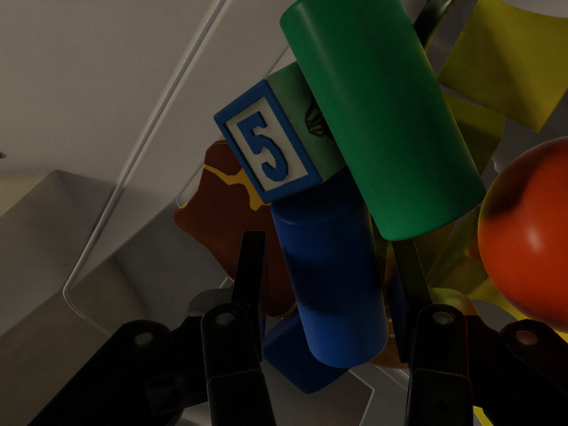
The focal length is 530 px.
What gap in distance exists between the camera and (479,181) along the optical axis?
0.407 ft

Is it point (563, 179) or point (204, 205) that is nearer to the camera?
point (563, 179)

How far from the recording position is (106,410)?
109 millimetres

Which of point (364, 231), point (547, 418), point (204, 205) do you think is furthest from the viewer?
point (204, 205)

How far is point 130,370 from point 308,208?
64 mm

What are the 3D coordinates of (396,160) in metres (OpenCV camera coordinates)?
(0.025, -0.012, 0.118)

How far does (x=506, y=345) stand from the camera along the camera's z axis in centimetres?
11.9

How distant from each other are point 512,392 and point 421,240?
61 mm

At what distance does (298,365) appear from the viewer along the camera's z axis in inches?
8.13

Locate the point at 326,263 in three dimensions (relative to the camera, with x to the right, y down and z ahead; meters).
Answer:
(0.012, 0.015, 0.152)

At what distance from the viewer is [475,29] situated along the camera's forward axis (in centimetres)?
12.0

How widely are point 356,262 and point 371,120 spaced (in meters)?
0.051

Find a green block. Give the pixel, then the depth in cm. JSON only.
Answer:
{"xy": [364, 98], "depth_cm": 11.6}

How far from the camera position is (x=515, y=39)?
118 millimetres

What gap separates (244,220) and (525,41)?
11.5 cm

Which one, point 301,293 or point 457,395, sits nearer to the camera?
point 457,395

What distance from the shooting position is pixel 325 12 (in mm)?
114

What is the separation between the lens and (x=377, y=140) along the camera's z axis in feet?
0.388
